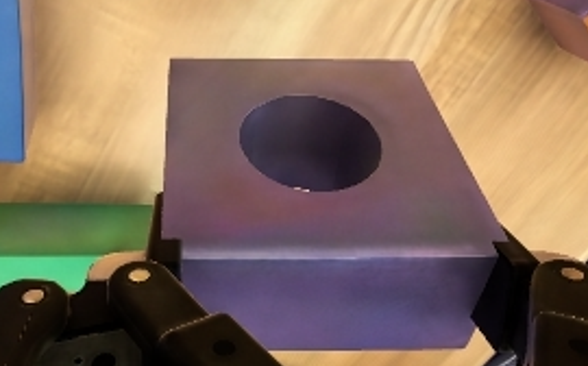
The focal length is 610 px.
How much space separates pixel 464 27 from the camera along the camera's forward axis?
26.8 centimetres

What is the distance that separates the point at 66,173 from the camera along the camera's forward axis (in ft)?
0.846

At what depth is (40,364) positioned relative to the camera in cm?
10.4

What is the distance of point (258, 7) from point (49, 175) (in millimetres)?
115

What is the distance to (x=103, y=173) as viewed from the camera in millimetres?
263

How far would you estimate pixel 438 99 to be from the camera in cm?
28.4

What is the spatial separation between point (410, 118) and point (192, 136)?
5.9cm

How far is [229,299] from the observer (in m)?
0.139

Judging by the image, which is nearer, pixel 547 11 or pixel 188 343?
pixel 188 343

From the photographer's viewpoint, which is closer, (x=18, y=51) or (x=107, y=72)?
(x=18, y=51)

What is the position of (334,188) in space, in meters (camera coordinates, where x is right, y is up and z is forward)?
(0.012, -0.001, 0.194)

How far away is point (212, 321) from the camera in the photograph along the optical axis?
9.6cm

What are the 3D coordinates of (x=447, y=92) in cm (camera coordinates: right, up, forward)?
(6.6, 4.1, 28.3)

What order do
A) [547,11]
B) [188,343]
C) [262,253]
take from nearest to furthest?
[188,343] < [262,253] < [547,11]

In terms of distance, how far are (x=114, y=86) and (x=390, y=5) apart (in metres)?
0.117

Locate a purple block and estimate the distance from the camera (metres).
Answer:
(399, 181), 0.152 metres

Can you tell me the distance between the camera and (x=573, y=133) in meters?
0.313

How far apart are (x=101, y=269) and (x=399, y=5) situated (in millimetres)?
179
